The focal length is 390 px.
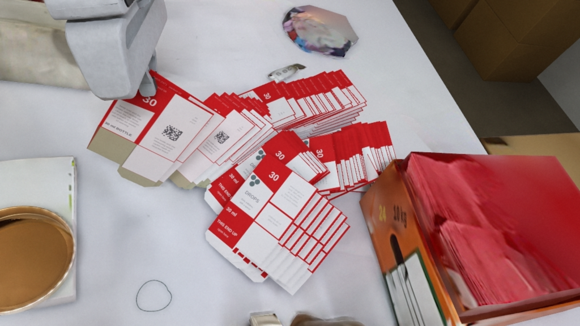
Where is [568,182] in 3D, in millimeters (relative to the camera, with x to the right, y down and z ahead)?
(516, 36, 729)

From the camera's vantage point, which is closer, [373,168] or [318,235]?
[318,235]

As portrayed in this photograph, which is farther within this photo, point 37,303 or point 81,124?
point 81,124

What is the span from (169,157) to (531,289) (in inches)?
21.46

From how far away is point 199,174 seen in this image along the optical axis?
27.21 inches

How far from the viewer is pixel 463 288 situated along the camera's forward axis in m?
0.547

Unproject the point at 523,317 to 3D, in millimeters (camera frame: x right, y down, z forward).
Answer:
(363, 240, 610)

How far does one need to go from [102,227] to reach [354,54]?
0.765m

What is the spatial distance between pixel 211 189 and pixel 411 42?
0.826 meters

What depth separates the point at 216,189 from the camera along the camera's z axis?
685 millimetres

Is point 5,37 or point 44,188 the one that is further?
point 5,37

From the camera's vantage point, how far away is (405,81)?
107.0 centimetres

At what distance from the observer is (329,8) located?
1.164 meters

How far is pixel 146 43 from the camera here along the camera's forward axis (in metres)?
0.426

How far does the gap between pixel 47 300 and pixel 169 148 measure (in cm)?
25.0

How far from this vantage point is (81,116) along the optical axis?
71.1 centimetres

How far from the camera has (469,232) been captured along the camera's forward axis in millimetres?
588
